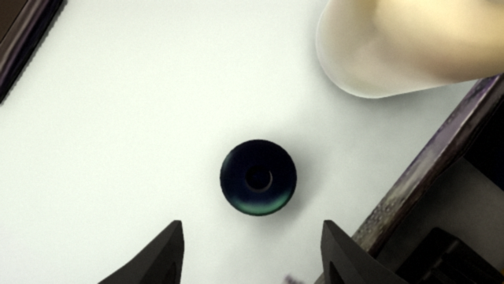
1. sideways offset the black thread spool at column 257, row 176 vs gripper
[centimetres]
Right: 0.2 centimetres
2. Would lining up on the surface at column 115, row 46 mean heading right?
No
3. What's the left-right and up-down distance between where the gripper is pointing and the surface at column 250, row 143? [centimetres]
Left: 0.1 centimetres, then up: 1.8 centimetres
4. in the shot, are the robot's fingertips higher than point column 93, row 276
Yes
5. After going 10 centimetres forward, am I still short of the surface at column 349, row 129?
No
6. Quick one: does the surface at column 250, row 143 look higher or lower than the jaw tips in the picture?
Higher
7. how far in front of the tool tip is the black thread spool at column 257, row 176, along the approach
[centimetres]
3.5 centimetres
